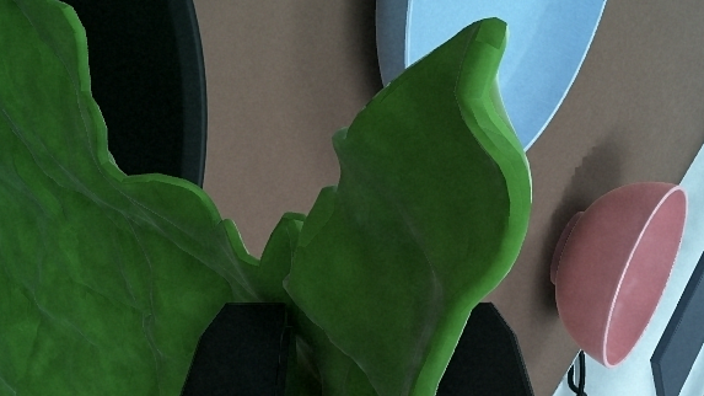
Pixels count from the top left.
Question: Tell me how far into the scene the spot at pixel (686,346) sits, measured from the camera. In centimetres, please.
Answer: 118.8

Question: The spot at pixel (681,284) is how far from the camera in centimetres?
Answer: 109.8

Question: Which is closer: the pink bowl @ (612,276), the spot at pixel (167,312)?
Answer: spot at pixel (167,312)

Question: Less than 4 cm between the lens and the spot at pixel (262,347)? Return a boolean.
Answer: false

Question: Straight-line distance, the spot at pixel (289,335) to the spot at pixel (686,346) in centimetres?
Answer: 119.4

